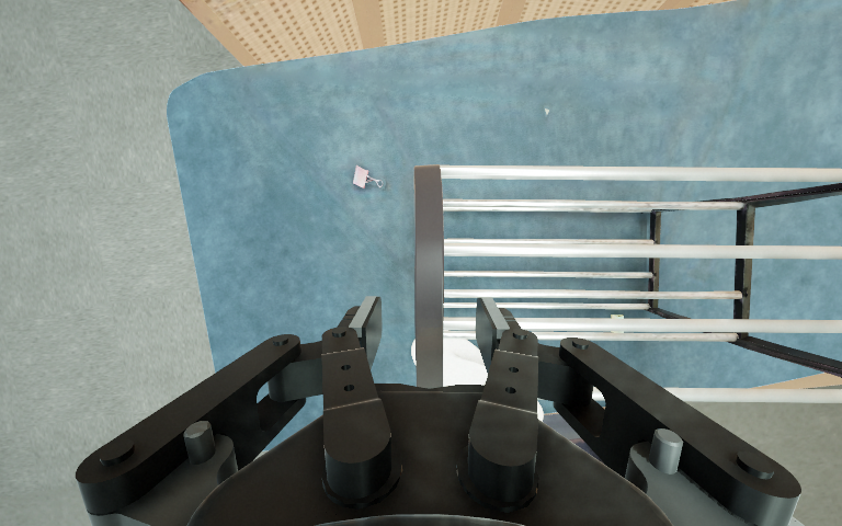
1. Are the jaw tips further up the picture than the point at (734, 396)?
yes
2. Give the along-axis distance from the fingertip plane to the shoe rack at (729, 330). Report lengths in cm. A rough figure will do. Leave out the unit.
8
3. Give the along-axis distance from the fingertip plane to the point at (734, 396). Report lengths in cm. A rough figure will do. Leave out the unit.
7
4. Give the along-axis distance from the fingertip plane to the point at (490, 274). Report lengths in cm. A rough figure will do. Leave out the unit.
42
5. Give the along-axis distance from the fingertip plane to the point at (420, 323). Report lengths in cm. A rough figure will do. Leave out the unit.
2
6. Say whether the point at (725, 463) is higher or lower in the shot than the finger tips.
lower
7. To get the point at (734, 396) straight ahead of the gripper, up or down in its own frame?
down
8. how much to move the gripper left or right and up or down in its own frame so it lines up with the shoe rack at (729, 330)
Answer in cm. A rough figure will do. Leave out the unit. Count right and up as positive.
[23, -5]
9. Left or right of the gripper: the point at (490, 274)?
right
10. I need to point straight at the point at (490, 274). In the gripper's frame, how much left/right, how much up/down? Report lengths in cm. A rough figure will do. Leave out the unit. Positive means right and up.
[11, -10]
